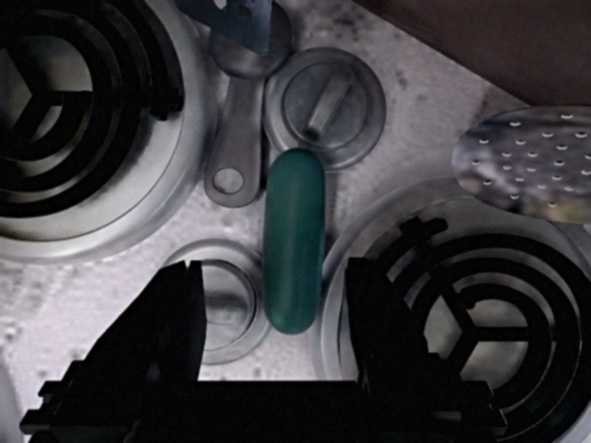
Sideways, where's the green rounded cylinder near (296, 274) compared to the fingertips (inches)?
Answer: 0.3 inches to the right.
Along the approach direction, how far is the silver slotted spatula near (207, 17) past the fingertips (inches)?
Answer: 1.1 inches.
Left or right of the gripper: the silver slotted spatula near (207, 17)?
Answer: Left.
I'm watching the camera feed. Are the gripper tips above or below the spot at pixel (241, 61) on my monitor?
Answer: Below.
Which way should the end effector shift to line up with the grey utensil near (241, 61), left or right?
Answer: Left.
